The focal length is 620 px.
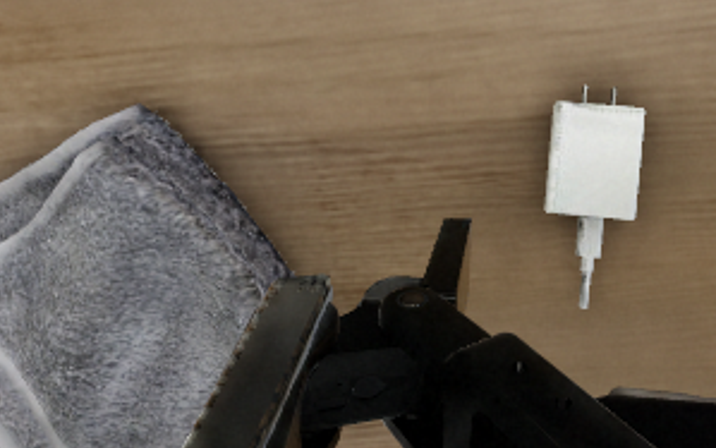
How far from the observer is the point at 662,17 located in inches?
9.50

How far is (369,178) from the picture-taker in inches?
11.77

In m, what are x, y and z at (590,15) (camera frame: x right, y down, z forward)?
(0.102, -0.092, 0.250)

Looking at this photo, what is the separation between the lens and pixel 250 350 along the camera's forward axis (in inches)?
3.91

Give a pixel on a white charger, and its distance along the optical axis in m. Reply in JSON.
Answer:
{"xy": [585, 135], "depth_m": 0.242}

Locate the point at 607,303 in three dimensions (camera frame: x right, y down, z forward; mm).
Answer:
(121, 39, 285)

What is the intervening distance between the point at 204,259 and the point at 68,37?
12.2 cm

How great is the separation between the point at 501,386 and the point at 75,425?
304 millimetres

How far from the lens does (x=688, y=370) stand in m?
0.284

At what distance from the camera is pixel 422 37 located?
27.3cm

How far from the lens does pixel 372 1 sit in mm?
275

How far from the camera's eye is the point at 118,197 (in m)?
0.289

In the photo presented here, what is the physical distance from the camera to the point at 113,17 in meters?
0.309
